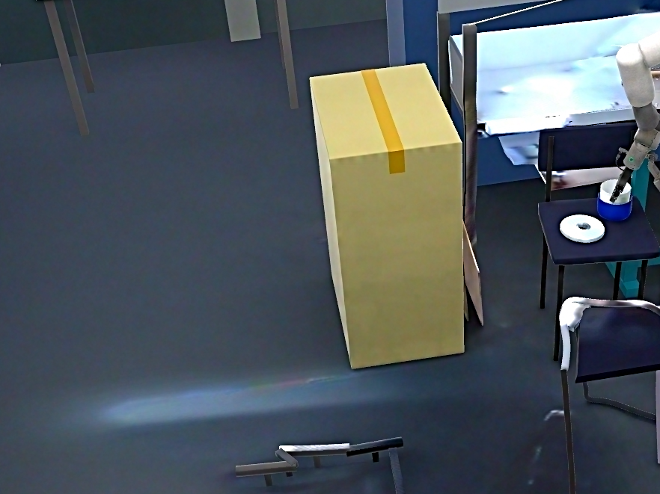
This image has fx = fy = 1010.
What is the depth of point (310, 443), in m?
3.404
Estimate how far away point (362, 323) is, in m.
3.559
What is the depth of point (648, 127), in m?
3.129
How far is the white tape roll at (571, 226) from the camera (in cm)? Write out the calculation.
True span: about 14.8 cm
Opposite edges: (560, 226), (604, 231)
Apparent span = sqrt((604 - 560)^2 + (231 - 226)^2) = 44 px
Depth = focal length * true span / apparent span = 1010 * 14.8 / 44 = 339.7 cm
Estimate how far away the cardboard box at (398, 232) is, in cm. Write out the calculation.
True span: about 104.0 cm
Opposite edges: (380, 68), (413, 360)
Apparent span = sqrt((413 - 380)^2 + (360 - 68)^2) = 294 px
Depth = focal length * true span / apparent span = 1010 * 104.0 / 294 = 357.3 cm
